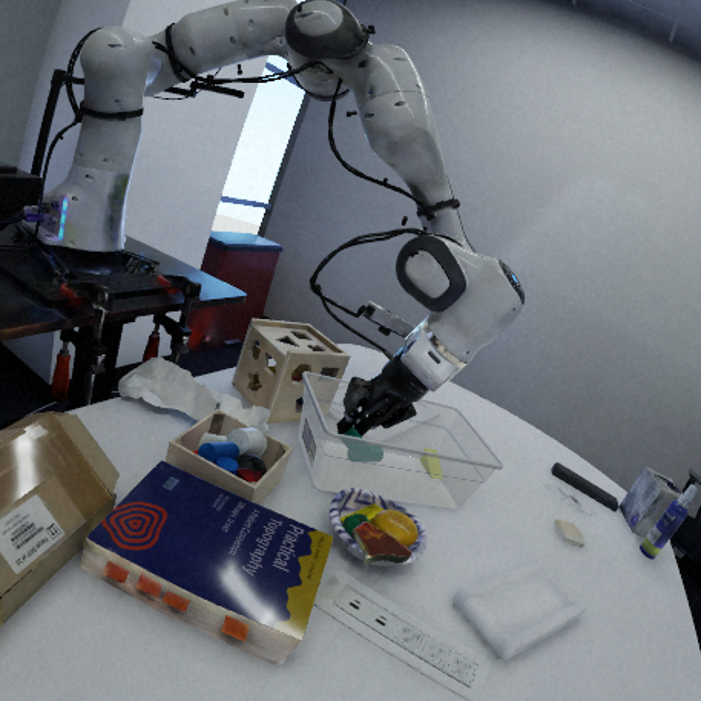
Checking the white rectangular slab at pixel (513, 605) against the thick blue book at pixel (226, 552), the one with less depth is the thick blue book.
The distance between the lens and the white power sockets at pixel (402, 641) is 0.526 metres.
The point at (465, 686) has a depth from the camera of 0.489 metres.
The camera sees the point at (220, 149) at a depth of 2.142 metres.
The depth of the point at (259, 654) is 0.437 metres.
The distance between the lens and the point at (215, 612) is 0.435 metres.
